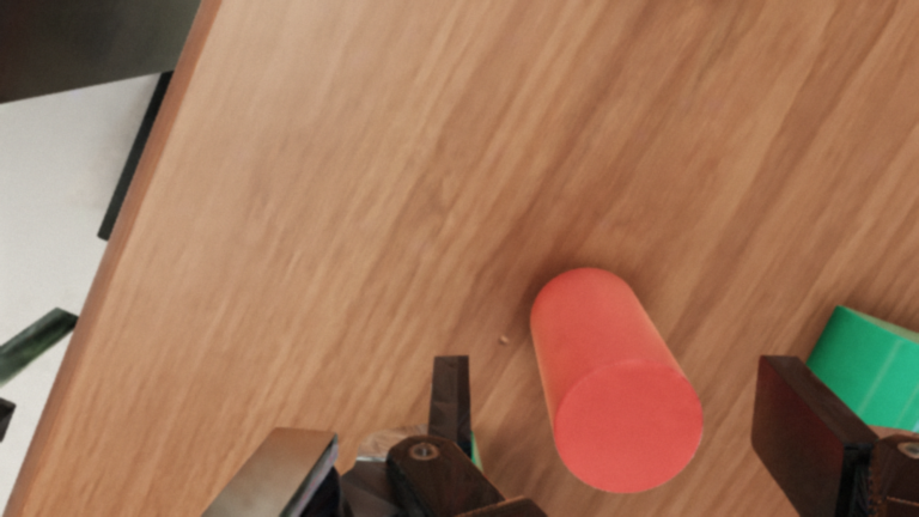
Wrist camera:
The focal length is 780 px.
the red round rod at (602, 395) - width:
1.2 in
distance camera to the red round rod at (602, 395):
6.1 in
